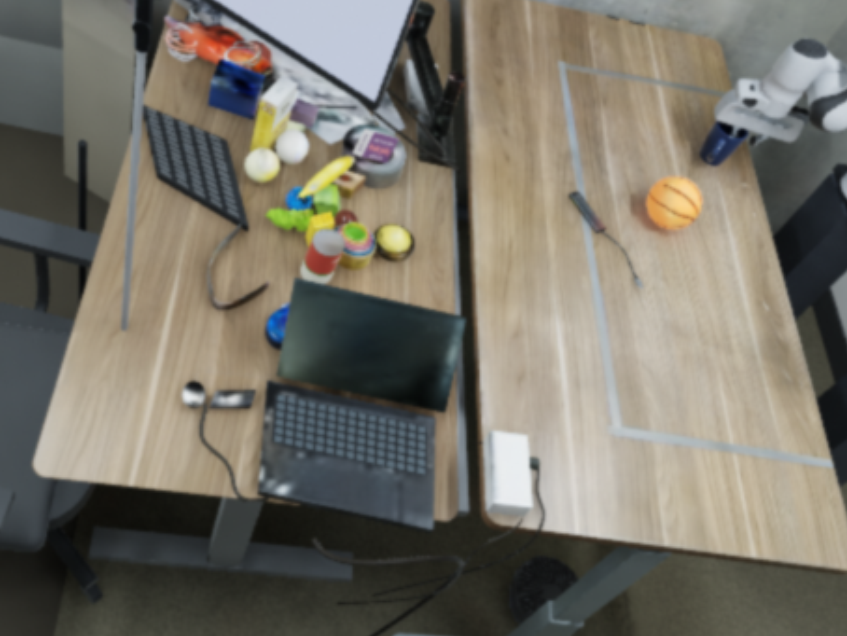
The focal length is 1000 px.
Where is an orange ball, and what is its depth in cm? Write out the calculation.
Pixel: (666, 196)
Edges: (647, 202), (702, 202)
Apparent size = 702 - 647 = 55 px
Physical size ≈ 11.8 cm
Depth = focal length * physical size / apparent size = 1000 * 11.8 / 55 = 214.5 cm
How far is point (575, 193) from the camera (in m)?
2.236
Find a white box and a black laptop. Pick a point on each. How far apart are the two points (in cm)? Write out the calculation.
White box: pixel (513, 482), depth ≈ 173.1 cm
Black laptop: pixel (383, 482), depth ≈ 176.3 cm
Gap across the image ≈ 22.7 cm
Depth gap = 176.3 - 173.1 = 3.2 cm
Total distance = sqrt(gap across the image^2 + depth gap^2) = sqrt(22.7^2 + 3.2^2) = 22.9 cm
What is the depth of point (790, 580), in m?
2.807
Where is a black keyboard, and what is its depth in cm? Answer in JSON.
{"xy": [176, 159], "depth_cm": 207.4}
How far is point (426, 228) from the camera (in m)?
2.158
